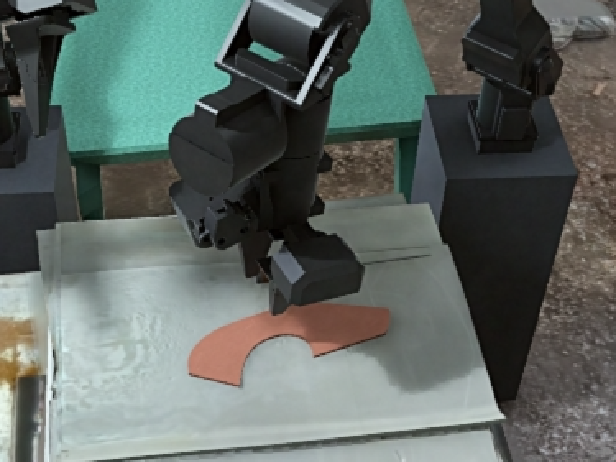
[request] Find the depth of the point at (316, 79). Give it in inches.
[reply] 30.4 in
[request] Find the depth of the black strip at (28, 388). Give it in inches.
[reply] 38.2 in
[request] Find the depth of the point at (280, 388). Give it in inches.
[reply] 36.8 in
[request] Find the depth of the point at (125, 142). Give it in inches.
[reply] 53.0 in
